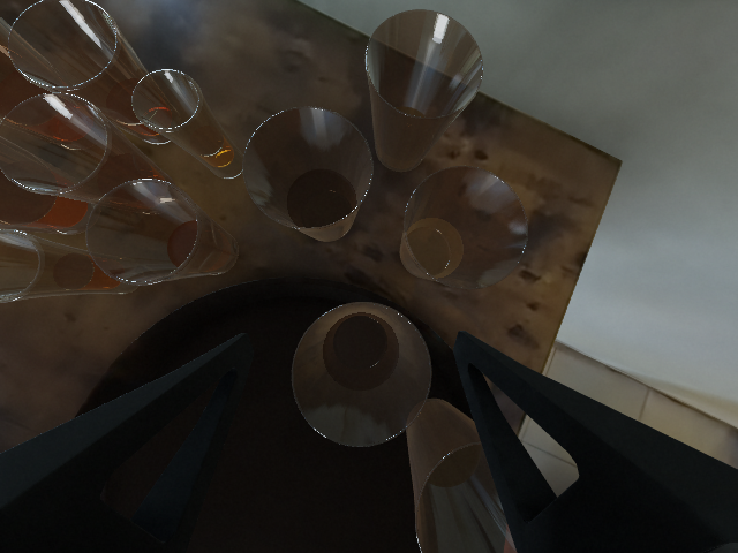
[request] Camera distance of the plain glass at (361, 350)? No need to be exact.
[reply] ~17 cm
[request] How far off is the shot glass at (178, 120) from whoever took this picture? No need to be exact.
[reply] ~17 cm
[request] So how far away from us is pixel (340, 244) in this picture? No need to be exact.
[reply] ~22 cm
